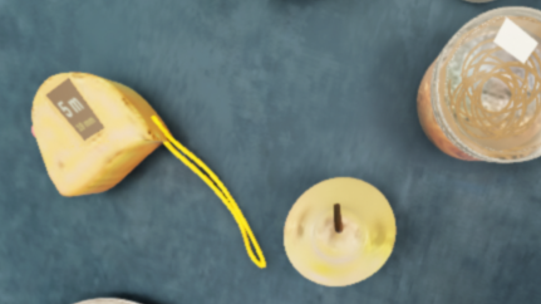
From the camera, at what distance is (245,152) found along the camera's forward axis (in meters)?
0.27

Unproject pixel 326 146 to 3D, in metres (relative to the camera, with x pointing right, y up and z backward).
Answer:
(0.042, 0.003, -0.257)

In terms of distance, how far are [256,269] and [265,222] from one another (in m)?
0.04

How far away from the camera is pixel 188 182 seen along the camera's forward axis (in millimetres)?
279

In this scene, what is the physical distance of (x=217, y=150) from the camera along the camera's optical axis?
27.4cm

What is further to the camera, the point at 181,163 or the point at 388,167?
the point at 181,163

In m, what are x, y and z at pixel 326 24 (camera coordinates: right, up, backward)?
(0.042, 0.088, -0.258)

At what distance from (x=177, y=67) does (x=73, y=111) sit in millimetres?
70

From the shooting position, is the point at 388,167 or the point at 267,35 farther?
the point at 267,35

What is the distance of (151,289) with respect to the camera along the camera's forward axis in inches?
11.18

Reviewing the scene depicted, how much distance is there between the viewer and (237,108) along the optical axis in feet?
0.89

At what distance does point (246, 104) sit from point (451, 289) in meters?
0.20

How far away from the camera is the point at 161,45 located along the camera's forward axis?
285 mm

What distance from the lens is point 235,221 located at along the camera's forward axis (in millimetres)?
271

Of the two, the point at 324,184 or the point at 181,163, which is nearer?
the point at 324,184

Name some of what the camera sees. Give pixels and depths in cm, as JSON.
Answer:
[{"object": "yellow tape measure", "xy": [82, 116], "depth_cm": 26.1}, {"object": "yellow pear", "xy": [320, 238], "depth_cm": 16.8}]

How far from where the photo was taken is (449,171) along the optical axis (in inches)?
9.29

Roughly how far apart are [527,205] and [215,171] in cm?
22.7
